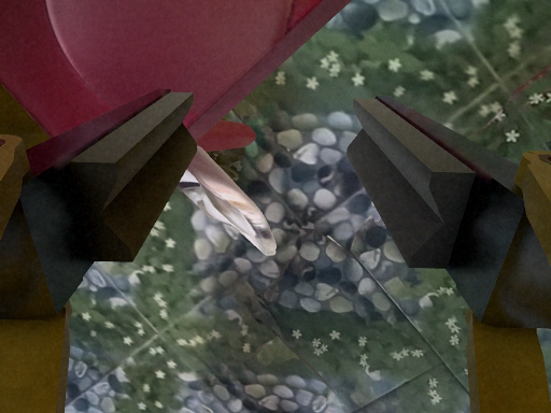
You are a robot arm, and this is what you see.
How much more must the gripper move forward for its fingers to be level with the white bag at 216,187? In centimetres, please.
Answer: 17.9 cm.
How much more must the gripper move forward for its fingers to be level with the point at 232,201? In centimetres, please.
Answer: 19.0 cm.
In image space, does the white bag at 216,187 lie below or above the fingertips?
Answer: Below.
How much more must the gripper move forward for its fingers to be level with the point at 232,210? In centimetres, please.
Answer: 19.8 cm.
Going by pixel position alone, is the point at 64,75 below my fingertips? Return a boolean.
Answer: False.
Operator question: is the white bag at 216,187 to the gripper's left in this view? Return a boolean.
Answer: True
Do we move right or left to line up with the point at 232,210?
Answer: Left.
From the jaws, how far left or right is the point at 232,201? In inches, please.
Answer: Left 1.5 in.
